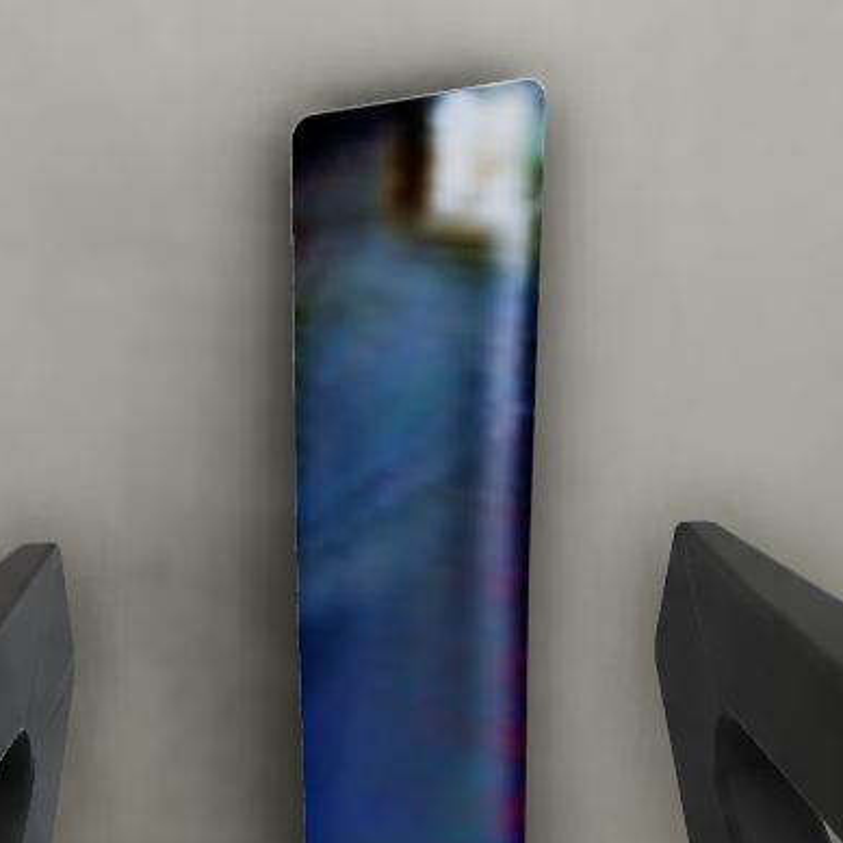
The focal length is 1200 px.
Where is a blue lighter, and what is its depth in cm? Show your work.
Location: (404, 638)
Opposite edges: (295, 463), (533, 463)
Size in pixels = 533 - 295 = 238 px
Real size ≈ 2.0 cm
Depth = focal length × real size / size in pixels = 1200 × 2.0 / 238 = 10.1 cm
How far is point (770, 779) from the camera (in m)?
0.084
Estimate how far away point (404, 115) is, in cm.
9.7
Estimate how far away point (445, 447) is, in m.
0.099
